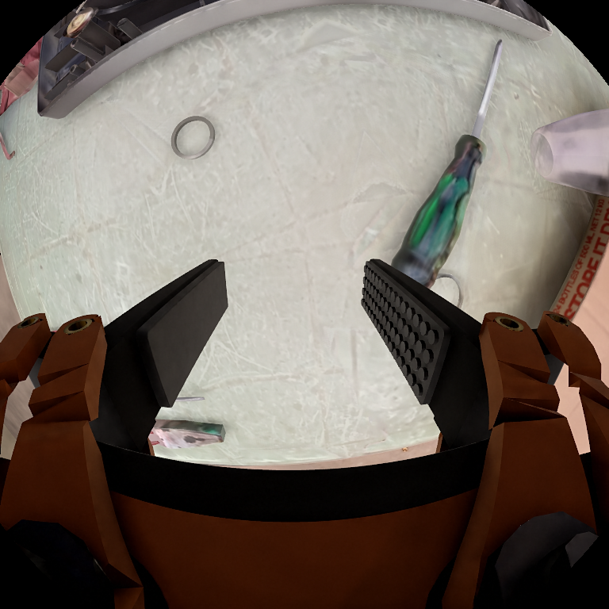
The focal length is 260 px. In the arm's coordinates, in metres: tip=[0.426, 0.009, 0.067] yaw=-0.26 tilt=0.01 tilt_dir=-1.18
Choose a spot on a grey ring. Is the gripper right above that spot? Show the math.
Grey ring: pixel (204, 120)
Where the gripper would land: (293, 253)
Offset right in the image ≈ -0.056 m
Offset up in the image ≈ 0.092 m
Image right, in the arm's axes = (cos(yaw), sin(yaw)) = (cos(-0.26), sin(-0.26)) = (0.966, -0.257)
Image up, in the arm's axes = (-sin(yaw), cos(yaw)) = (0.257, 0.966)
Move = offset right · image right + offset up · image up = -0.056 · (0.966, -0.257) + 0.092 · (0.257, 0.966) = (-0.030, 0.103) m
Goal = tip + move = (0.426, 0.009) + (-0.030, 0.103) = (0.396, 0.112) m
Distance to move = √((-0.030)² + 0.103²) = 0.107 m
Lined up (within 0.02 m)? 0.107 ≥ 0.02, so no
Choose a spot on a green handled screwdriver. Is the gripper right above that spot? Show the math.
Green handled screwdriver: pixel (434, 247)
Where the gripper would land: (293, 253)
Offset right in the image ≈ 0.083 m
Offset up in the image ≈ 0.013 m
Image right, in the arm's axes = (cos(yaw), sin(yaw)) = (cos(-0.26), sin(-0.26)) = (0.966, -0.257)
Image up, in the arm's axes = (-sin(yaw), cos(yaw)) = (0.257, 0.966)
Move = offset right · image right + offset up · image up = 0.083 · (0.966, -0.257) + 0.013 · (0.257, 0.966) = (0.084, -0.009) m
Goal = tip + move = (0.426, 0.009) + (0.084, -0.009) = (0.510, 0.000) m
Distance to move = √(0.084² + (-0.009)²) = 0.084 m
Lined up (within 0.02 m)? 0.084 ≥ 0.02, so no
